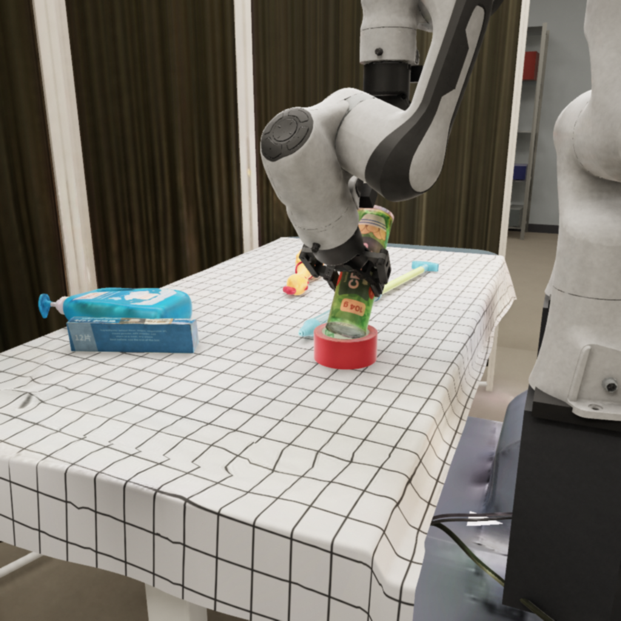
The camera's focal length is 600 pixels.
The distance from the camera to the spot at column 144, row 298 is 107 cm.
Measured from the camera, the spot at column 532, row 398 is 82 cm away.
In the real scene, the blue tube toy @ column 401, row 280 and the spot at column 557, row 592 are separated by 71 cm, point to point.
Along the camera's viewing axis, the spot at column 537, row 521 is 82 cm out.
